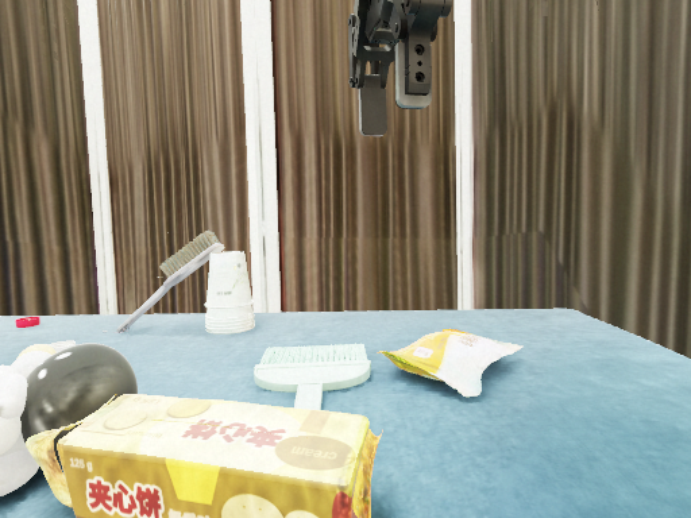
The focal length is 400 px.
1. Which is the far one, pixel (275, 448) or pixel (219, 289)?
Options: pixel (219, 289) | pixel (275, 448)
pixel (219, 289)
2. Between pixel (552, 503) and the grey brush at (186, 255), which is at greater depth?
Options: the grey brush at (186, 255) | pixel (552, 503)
the grey brush at (186, 255)
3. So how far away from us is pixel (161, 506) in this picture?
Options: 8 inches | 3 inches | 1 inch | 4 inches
8 inches
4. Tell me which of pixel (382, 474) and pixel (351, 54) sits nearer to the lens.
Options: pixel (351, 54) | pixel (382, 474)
pixel (382, 474)
